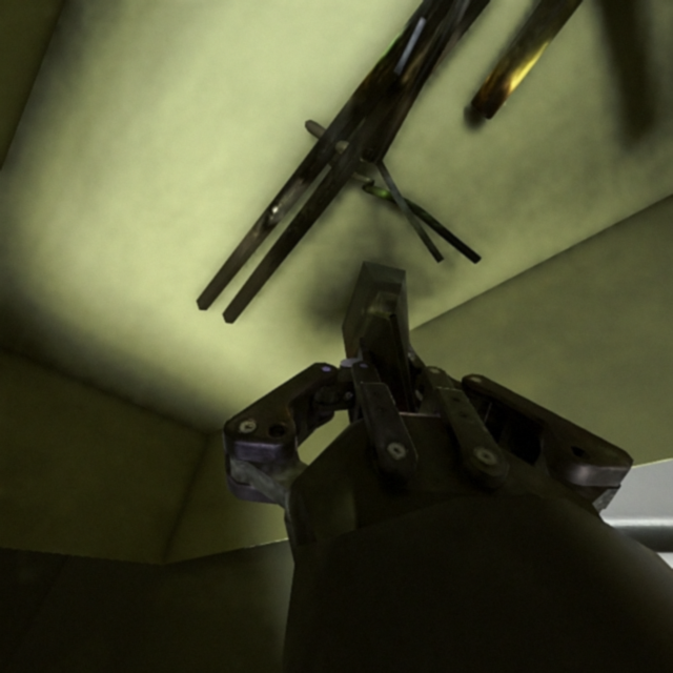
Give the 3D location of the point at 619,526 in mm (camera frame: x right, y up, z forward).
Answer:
(275, -184, 254)

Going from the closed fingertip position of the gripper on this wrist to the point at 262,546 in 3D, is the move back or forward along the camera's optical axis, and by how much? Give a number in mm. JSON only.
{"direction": "forward", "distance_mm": 96}

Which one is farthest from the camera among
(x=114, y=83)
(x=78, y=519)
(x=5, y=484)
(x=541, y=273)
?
(x=78, y=519)

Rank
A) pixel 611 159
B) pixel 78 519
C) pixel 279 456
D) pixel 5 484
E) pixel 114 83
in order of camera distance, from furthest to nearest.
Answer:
pixel 78 519
pixel 5 484
pixel 611 159
pixel 114 83
pixel 279 456

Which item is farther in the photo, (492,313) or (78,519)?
(78,519)

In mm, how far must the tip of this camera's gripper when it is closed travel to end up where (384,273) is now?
59

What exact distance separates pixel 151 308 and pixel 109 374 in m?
0.149

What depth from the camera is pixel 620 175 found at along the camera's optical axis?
7.75 inches

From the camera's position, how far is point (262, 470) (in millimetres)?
78

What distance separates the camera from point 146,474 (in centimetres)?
35.8

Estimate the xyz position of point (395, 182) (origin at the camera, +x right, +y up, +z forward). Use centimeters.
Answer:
(4.5, 11.7, 19.8)

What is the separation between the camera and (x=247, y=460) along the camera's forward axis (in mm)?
80

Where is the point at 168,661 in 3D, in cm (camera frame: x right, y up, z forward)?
(-16.6, -32.2, 25.9)

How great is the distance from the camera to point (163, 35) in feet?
0.481

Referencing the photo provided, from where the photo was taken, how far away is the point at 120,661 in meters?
0.297

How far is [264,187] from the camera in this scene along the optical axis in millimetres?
199

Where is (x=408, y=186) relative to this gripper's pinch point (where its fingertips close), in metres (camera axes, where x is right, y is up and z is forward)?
(0.025, 0.126, 0.026)

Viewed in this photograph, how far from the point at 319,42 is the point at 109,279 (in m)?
0.255

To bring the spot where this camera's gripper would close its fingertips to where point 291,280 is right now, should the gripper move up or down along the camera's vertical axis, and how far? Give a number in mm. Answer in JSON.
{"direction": "up", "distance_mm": 66}

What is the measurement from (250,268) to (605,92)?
0.910 ft

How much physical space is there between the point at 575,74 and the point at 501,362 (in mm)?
189

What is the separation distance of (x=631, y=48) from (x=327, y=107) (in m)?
0.180

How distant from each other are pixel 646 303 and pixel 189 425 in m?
0.545

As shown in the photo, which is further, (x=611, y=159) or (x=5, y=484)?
(x=5, y=484)

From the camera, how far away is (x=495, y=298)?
0.827 ft

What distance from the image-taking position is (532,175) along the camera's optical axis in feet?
0.643
